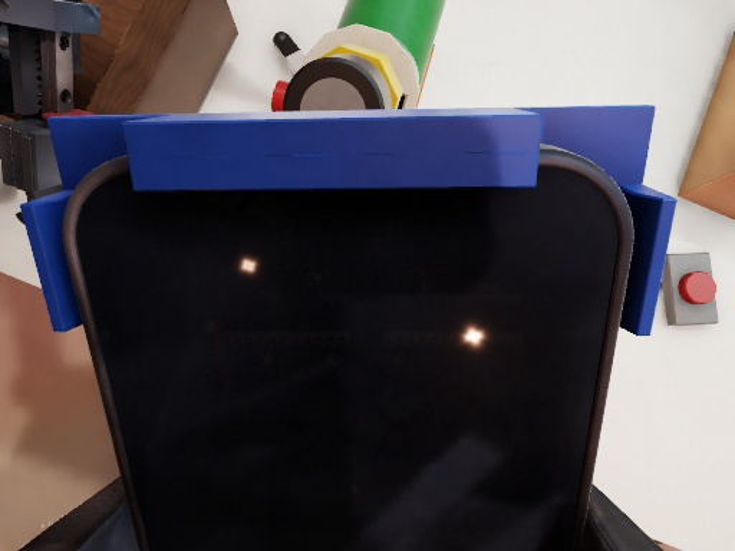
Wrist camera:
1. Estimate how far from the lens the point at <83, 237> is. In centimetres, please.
Depth: 7.2 centimetres.
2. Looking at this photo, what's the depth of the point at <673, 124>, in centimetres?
Looks like 40.2 centimetres.
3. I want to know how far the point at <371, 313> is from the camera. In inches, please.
It's roughly 2.9 inches from the lens.
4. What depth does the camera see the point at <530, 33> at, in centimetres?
I'd estimate 40.6 centimetres.
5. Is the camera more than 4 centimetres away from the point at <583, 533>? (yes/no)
yes
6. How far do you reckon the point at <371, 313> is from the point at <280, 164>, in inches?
Roughly 1.0 inches in a straight line.
